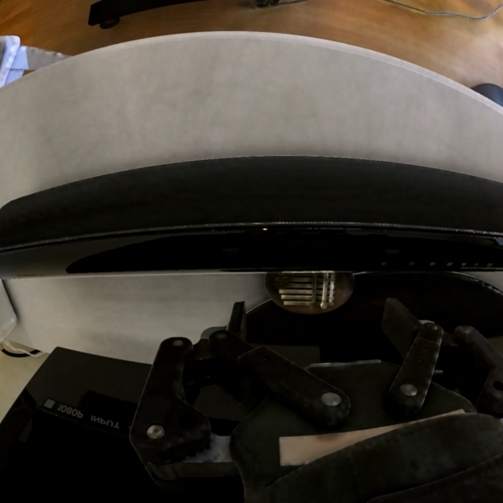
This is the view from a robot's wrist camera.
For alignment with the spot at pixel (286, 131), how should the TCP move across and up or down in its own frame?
Left by 1.5 centimeters, up by 11.7 centimeters
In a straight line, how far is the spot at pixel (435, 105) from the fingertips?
18.7 centimeters
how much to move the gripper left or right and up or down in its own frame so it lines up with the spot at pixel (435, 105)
Right by 10.4 centimeters, up by 15.2 centimeters
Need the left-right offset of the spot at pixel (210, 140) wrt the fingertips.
Left by 7.1 centimeters
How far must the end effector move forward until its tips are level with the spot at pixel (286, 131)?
4.4 centimeters
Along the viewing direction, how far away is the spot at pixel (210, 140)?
17.7 centimeters
